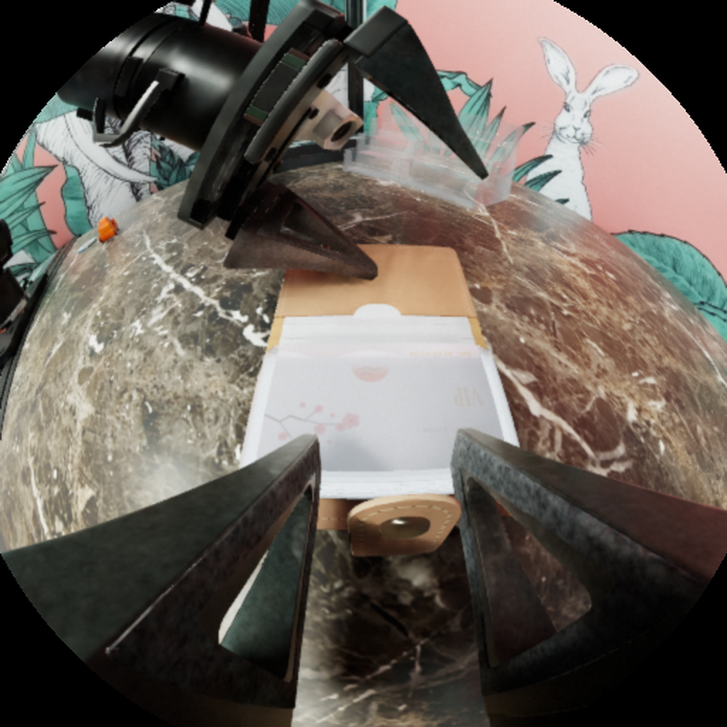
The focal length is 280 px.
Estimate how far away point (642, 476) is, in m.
0.082
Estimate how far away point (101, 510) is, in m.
0.075
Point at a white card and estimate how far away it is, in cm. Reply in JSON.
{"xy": [372, 350], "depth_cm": 11.5}
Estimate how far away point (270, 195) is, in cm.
12.3
